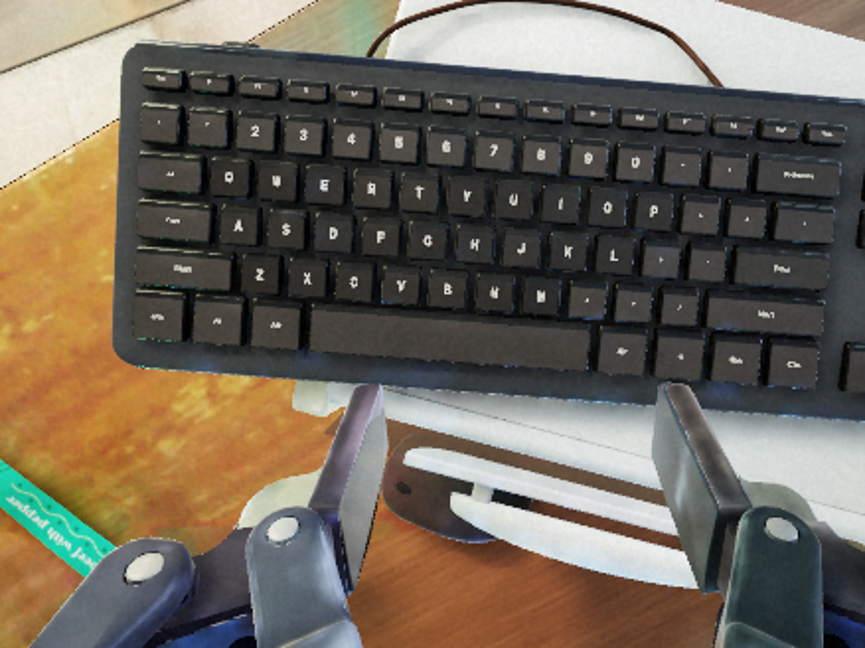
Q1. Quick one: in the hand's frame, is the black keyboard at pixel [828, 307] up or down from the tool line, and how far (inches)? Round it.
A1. The up/down move of the end effector in its own frame that lines it up with the black keyboard at pixel [828, 307] is 1in down.

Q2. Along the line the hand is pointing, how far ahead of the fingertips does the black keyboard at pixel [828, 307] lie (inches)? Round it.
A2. For the fingertips to be even with the black keyboard at pixel [828, 307], the arm must advance 4in.

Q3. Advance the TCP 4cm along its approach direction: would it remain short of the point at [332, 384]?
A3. Yes.

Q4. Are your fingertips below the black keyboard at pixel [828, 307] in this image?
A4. Yes.

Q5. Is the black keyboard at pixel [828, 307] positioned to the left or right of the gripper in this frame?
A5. Relative to the end effector, the black keyboard at pixel [828, 307] falls on the right.

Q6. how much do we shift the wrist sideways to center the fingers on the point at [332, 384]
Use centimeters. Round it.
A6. The lateral move that lines the hand up with the point at [332, 384] is 8cm left.

